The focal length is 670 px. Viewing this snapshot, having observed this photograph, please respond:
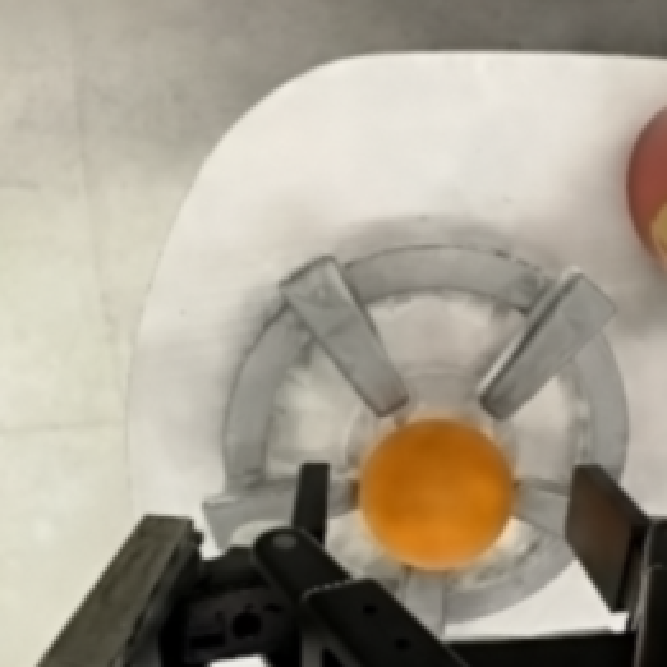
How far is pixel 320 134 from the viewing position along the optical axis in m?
0.196

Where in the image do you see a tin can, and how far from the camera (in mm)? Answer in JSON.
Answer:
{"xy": [660, 200], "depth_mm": 174}

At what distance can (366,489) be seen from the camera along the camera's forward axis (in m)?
0.177

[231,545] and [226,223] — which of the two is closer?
[231,545]

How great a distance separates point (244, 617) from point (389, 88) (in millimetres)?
152

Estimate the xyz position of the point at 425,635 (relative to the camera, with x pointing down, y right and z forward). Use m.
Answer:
(0.040, 0.012, 0.083)

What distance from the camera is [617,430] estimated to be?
202 millimetres

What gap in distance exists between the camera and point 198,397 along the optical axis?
0.213 meters

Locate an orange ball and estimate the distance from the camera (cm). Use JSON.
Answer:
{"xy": [466, 486], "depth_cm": 16.2}

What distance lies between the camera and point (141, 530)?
109 millimetres

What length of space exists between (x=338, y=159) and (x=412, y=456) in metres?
0.090

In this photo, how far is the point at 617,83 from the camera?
191 millimetres

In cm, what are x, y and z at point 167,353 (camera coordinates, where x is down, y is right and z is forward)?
(0.6, -5.3, 21.0)

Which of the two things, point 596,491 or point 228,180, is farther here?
point 228,180

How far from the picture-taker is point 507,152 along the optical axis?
0.644 feet

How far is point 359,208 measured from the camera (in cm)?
20.1

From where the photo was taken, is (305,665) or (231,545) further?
(231,545)

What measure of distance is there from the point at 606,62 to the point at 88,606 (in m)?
0.203

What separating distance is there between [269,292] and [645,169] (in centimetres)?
12.1
